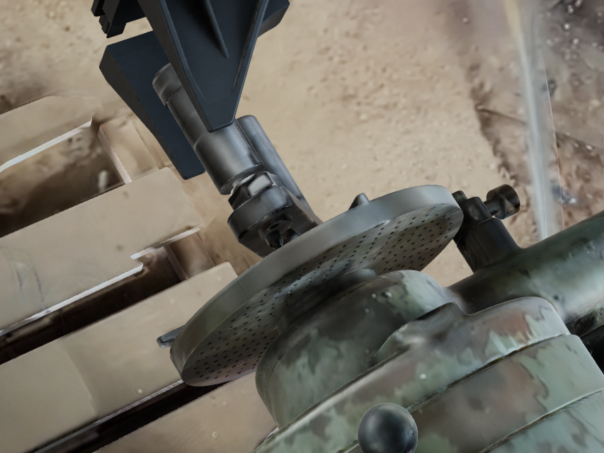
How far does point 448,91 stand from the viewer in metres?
2.19

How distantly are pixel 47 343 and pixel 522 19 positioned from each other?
0.93 metres

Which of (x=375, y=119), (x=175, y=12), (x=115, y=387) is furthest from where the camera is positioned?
(x=375, y=119)

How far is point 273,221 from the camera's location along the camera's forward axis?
63.4 centimetres

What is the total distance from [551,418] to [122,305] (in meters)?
1.37

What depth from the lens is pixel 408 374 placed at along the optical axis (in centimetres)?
58.5

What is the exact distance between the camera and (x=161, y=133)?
687 mm

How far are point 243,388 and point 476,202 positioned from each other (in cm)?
116.7

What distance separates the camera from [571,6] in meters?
2.32

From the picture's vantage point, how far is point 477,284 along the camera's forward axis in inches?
26.93

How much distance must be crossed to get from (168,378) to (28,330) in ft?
0.63

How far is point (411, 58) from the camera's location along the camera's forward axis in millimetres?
2203

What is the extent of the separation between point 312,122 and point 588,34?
497mm

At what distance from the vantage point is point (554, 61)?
2.27 metres

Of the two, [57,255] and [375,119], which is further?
[375,119]

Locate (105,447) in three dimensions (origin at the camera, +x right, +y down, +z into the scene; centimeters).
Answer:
(-23.6, 26.6, 178.0)

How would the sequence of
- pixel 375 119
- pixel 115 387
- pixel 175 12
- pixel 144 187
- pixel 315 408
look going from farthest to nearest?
pixel 375 119
pixel 144 187
pixel 115 387
pixel 175 12
pixel 315 408

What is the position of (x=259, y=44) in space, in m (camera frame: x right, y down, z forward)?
(-0.062, -0.264, 2.145)

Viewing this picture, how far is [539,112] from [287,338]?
64.21 inches

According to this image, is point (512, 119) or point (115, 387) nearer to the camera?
point (115, 387)

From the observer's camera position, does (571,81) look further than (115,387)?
Yes

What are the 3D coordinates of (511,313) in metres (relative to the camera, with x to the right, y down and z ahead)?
(0.087, 0.036, 0.612)

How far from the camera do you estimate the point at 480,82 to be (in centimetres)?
221.6
